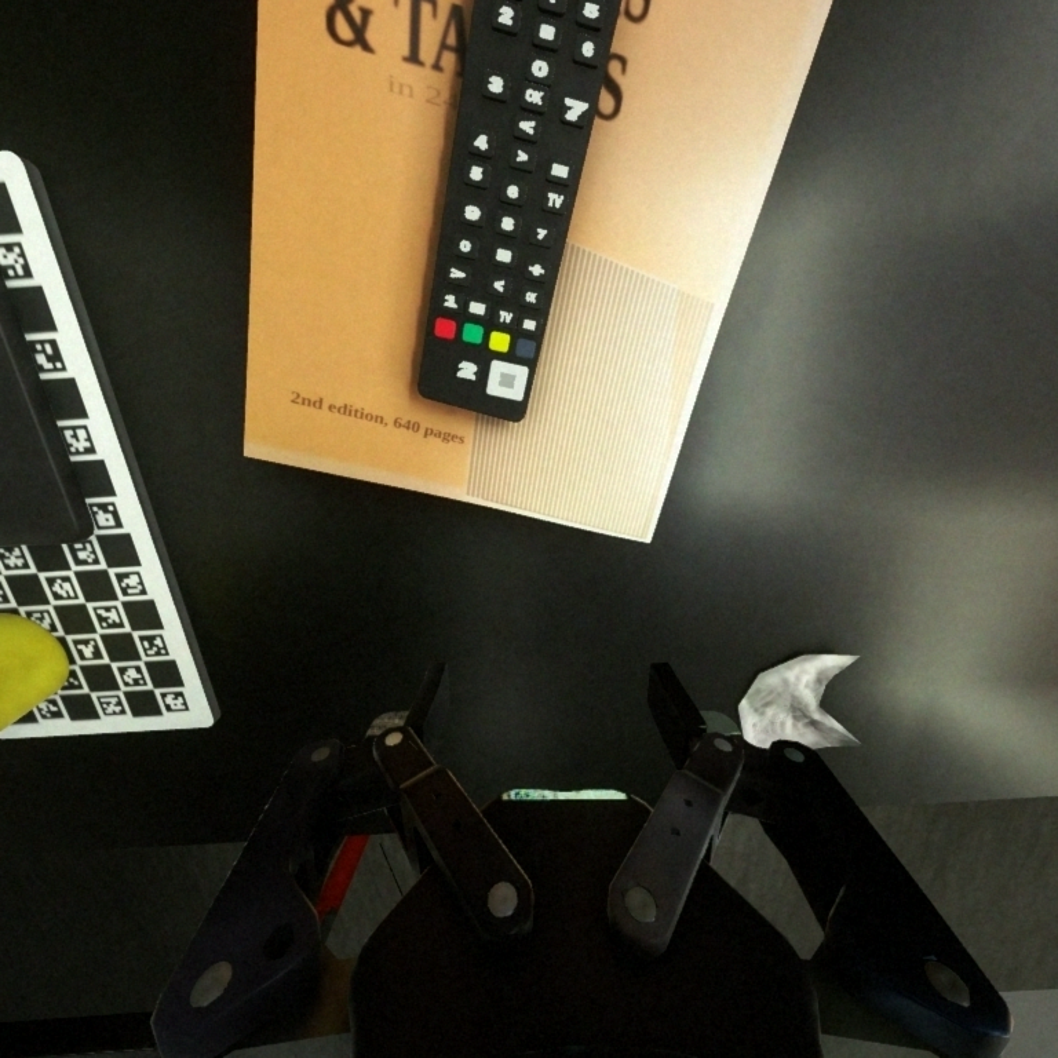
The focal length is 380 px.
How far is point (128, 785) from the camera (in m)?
0.27
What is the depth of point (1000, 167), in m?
0.17
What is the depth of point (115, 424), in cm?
19.5
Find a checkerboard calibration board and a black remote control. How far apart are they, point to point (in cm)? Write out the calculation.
Checkerboard calibration board: at (160, 677), depth: about 23.4 cm
Black remote control: at (514, 241), depth: about 13.3 cm
Difference across the image: about 29.2 cm
Depth difference = 23.4 - 13.3 = 10.1 cm
Distance = sqrt(difference across the image^2 + depth difference^2) = sqrt(29.2^2 + 10.1^2) = 30.9 cm
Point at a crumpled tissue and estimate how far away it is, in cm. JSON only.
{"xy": [799, 690], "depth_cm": 24.0}
